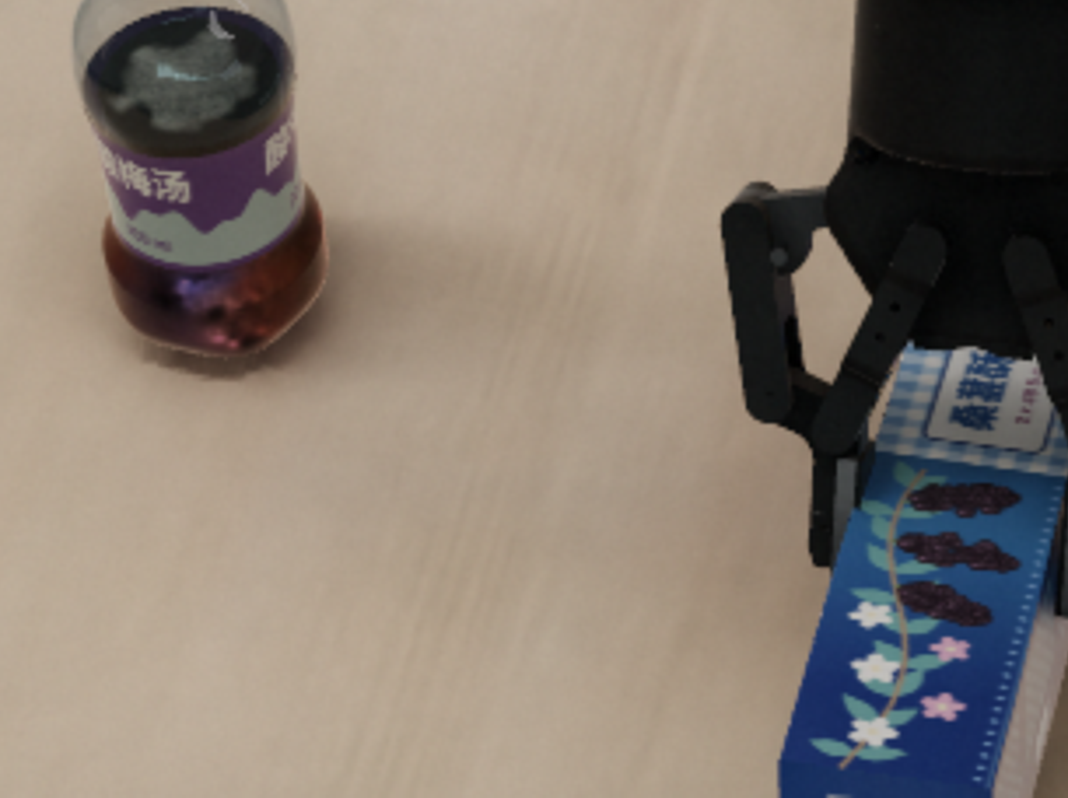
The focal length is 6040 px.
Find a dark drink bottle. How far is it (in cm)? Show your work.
Pixel: (211, 215)
Edge pixels: (101, 172), (297, 142)
Size in pixels = sqrt((297 - 101)^2 + (172 - 142)^2) = 198 px
True size ≈ 5.5 cm
Distance from the camera = focal length * true size / size in pixels = 6040 * 5.5 / 198 = 167.8 cm
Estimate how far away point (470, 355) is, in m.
1.734
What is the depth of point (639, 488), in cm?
169.6
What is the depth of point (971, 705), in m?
1.500
